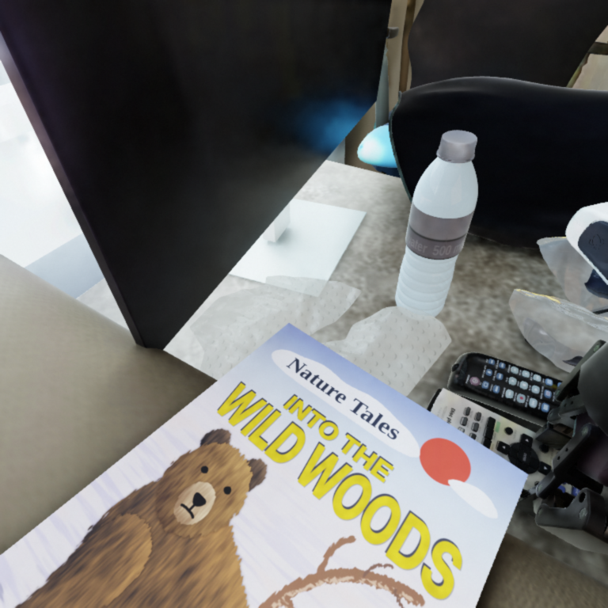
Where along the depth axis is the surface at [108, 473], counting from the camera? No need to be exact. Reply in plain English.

Maybe 0.18 m.

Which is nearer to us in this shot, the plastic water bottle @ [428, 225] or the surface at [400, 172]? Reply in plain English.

The nearer one is the plastic water bottle @ [428, 225].

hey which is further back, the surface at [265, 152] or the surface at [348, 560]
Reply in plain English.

The surface at [265, 152] sits farther back.

